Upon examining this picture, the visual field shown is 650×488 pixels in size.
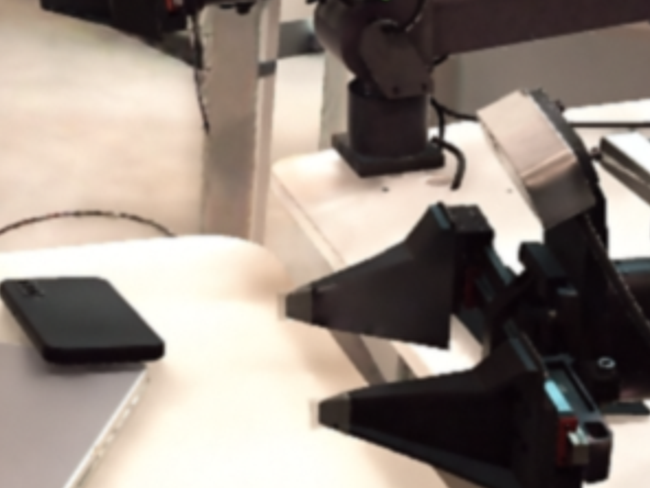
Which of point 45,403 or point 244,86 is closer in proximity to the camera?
point 45,403

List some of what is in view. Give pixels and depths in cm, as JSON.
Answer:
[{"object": "black phone", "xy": [95, 306], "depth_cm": 119.7}]

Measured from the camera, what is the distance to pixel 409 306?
73.5 cm

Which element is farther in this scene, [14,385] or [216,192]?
[216,192]

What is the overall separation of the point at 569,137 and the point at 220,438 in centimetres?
50.6

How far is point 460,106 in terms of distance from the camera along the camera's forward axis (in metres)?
2.337

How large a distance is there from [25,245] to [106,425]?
78.07 inches

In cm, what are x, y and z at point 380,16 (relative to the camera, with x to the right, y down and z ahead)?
(4.0, -16.0, 124.6)

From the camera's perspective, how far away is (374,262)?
2.389ft

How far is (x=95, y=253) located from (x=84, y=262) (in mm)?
18

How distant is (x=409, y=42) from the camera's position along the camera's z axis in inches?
49.24

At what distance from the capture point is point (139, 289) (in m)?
1.281

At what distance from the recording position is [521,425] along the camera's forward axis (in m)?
0.644

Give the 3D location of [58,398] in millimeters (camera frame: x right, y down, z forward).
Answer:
(-164, 95, 1083)

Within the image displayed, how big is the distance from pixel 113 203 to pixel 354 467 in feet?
7.094

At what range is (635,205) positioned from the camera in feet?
4.106

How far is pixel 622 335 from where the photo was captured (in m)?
0.677

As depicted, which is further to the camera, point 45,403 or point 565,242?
point 45,403
